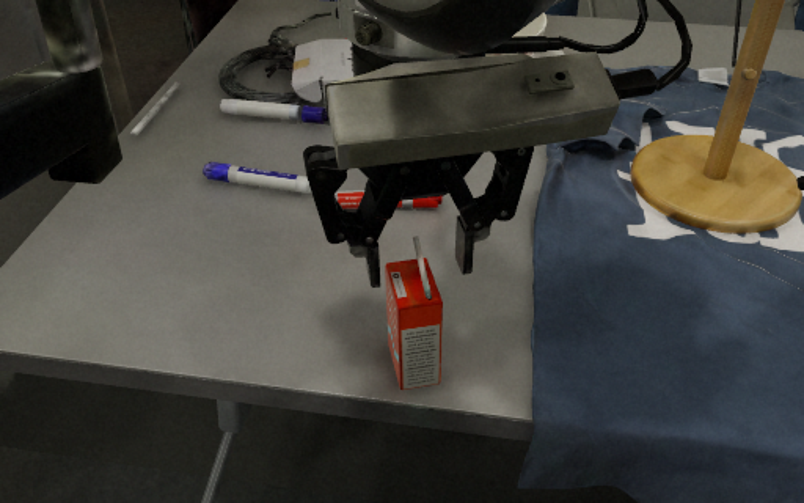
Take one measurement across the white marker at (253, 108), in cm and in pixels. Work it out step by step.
True size ≈ 9.9 cm
Endpoints: (220, 105), (301, 113)
Size in pixels = sqrt((301 - 220)^2 + (113 - 105)^2) = 81 px
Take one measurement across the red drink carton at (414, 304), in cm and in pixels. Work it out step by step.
True size ≈ 9.8 cm
Endpoints: (412, 259), (418, 387)
Size in pixels = sqrt((418 - 412)^2 + (387 - 259)^2) = 128 px
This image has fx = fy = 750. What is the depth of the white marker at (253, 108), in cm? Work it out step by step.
Distance = focal length * true size / size in pixels = 750 * 9.9 / 81 = 91.7 cm
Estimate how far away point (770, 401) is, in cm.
54.9
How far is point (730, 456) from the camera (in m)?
0.523
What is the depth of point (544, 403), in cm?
54.8
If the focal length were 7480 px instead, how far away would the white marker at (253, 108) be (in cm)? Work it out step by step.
Distance = focal length * true size / size in pixels = 7480 * 9.9 / 81 = 914.2 cm
